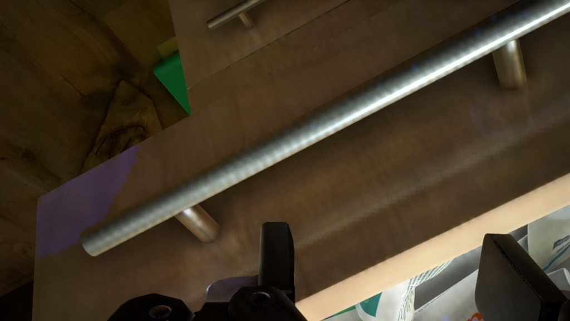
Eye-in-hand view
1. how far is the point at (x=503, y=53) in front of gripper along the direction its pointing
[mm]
54
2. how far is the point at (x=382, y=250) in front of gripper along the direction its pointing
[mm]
34
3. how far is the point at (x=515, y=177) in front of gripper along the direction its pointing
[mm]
35
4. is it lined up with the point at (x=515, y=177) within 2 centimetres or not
no
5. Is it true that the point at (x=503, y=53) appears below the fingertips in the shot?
no
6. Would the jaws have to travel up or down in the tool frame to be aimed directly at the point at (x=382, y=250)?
down
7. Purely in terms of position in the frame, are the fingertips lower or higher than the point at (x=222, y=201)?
lower
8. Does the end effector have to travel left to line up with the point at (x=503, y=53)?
no
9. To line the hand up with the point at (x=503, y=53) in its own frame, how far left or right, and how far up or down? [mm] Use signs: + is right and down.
[47, -47]
